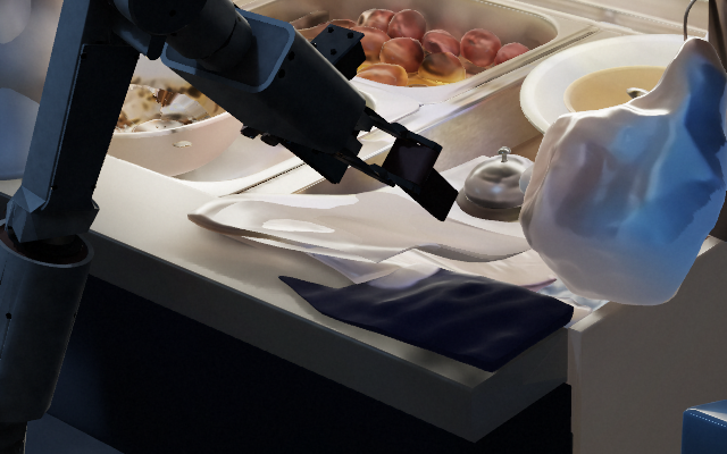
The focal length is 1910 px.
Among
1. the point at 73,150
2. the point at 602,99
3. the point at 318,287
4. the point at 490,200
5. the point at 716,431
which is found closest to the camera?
the point at 73,150

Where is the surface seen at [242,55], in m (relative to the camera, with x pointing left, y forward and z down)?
(0.065, 1.031, -0.093)

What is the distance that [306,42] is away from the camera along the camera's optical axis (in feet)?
3.378

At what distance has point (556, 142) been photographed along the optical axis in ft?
4.349

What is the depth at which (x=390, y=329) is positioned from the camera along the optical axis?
1316 mm

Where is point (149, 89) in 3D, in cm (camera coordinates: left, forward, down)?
(20.7, 184.3, -13.3)

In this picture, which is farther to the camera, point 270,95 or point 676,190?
point 676,190

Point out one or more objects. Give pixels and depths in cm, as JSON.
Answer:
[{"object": "glossy brown oval food", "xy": [451, 67], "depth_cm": 193.7}, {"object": "dark blue rag", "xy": [410, 292], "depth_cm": 135.8}]

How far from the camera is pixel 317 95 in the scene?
41.15 inches

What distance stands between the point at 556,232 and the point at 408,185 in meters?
0.228

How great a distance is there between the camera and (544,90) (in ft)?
5.702

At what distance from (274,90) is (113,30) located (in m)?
0.123

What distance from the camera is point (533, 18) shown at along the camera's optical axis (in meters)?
1.929

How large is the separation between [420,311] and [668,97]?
0.226 m

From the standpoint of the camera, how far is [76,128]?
0.941m

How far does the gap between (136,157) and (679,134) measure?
22.22 inches

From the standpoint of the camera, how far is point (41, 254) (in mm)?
964

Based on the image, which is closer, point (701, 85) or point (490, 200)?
point (701, 85)
